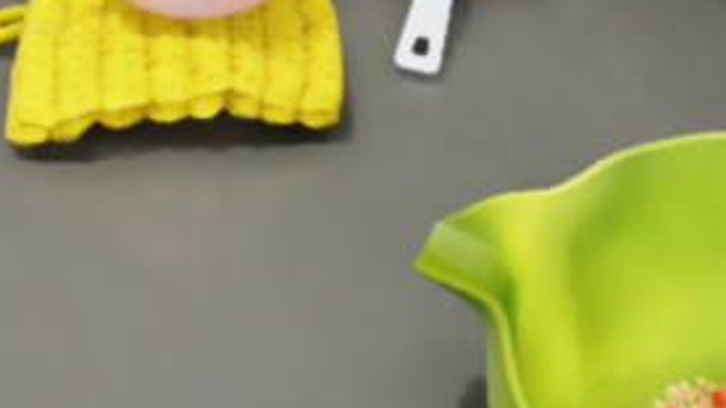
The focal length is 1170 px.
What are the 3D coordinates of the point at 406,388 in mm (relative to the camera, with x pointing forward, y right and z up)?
(394, 14, -60)

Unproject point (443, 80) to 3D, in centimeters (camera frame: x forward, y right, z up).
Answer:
(51.7, 3.5, 5.4)

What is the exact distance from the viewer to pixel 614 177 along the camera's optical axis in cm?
35.4

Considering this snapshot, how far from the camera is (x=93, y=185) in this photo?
0.442 meters

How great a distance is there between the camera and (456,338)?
0.412 m

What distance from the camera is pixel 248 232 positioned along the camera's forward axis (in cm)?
43.5

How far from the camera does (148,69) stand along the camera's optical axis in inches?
17.73

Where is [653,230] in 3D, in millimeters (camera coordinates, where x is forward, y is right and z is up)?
(378, 89, -8)

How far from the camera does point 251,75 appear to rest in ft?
1.471

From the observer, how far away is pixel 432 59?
1.683 feet

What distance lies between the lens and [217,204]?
444mm

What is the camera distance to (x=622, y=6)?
1.894 ft

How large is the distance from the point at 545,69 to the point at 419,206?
0.114 m

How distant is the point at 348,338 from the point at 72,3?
199 millimetres

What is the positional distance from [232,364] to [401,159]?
0.412ft
